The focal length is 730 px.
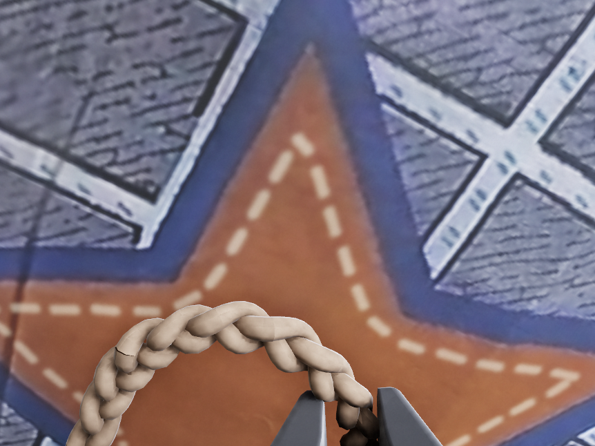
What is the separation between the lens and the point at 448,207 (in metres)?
0.12

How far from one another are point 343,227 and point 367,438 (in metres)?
0.04

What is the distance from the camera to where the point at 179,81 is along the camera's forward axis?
115 millimetres

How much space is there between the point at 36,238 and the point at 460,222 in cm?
7.3

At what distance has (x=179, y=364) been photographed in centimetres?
13.8

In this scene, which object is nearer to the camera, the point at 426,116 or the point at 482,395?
the point at 426,116

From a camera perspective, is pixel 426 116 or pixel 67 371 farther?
pixel 67 371

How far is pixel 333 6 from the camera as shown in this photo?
0.11m

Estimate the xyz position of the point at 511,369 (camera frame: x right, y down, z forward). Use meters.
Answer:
(0.040, 0.027, 0.137)

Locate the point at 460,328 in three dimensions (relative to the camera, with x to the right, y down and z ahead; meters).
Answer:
(0.030, 0.019, 0.134)

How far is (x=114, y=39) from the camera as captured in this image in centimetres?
11.1

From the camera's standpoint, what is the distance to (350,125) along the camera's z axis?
0.12 metres

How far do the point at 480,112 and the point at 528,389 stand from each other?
0.06 metres

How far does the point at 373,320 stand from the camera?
0.13 meters

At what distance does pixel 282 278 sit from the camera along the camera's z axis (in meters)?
0.13

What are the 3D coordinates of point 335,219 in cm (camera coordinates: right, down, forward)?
(0.6, -0.1, 12.5)

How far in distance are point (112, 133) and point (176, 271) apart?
0.03 m

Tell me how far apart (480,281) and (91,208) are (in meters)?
0.07

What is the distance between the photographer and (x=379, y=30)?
0.11 m

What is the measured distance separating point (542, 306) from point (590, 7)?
2.04 inches

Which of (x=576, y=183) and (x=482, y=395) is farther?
(x=482, y=395)
